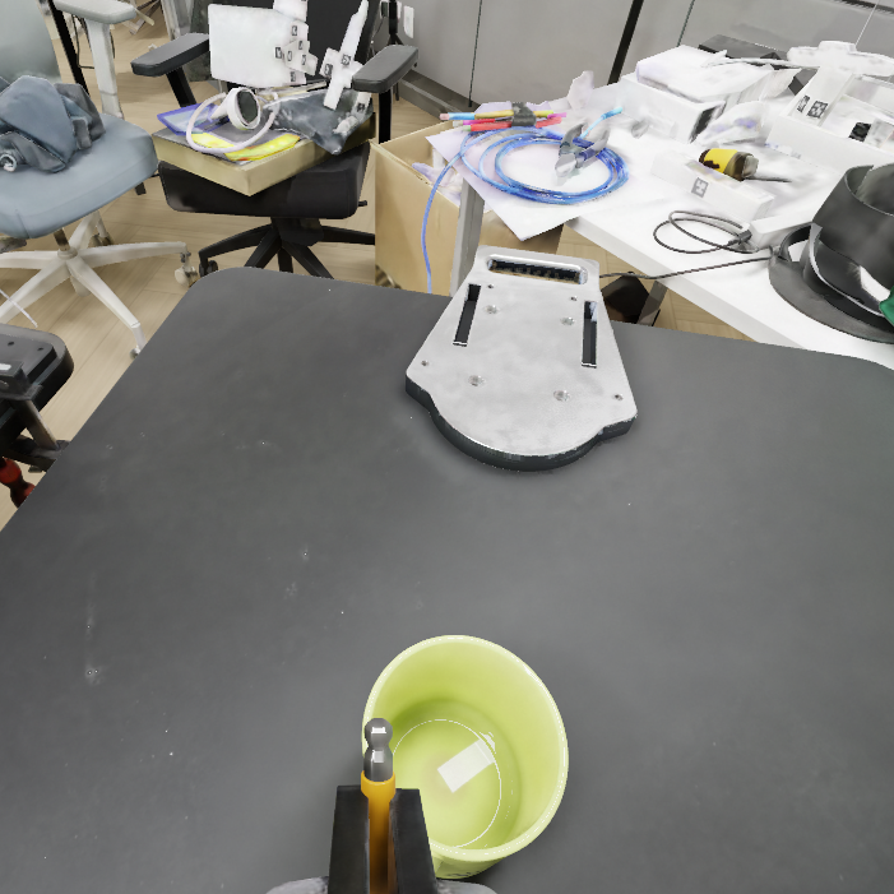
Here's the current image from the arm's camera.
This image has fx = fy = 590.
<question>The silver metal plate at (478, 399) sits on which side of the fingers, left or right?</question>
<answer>right</answer>
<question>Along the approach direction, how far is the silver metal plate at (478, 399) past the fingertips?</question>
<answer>approximately 34.5 cm</answer>
